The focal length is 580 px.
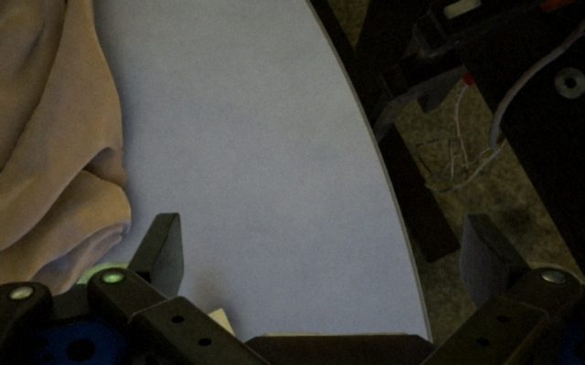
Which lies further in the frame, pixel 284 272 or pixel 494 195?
pixel 494 195

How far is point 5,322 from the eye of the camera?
0.114m

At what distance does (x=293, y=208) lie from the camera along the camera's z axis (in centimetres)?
35.5

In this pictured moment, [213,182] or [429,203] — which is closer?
[213,182]

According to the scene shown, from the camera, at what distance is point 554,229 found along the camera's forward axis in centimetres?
107.4

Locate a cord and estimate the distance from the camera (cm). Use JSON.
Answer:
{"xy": [531, 69], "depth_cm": 32.5}

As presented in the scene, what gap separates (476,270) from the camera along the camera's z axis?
0.160 metres

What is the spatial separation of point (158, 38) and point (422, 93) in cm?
19.5

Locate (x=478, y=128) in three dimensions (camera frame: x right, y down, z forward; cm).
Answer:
(35.4, -10.3, 110.1)

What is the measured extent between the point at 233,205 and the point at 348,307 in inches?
3.65

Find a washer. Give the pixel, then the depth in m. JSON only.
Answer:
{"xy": [562, 75], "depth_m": 0.345}

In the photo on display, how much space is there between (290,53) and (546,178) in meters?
0.173

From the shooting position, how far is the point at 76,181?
347 millimetres

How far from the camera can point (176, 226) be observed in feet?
0.555

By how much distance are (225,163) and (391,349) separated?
260 mm

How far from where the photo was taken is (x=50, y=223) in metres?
0.334

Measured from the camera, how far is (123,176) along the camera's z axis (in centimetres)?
35.5

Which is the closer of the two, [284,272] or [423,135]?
[284,272]

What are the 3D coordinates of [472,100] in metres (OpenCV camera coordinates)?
(0.344, -0.157, 1.108)
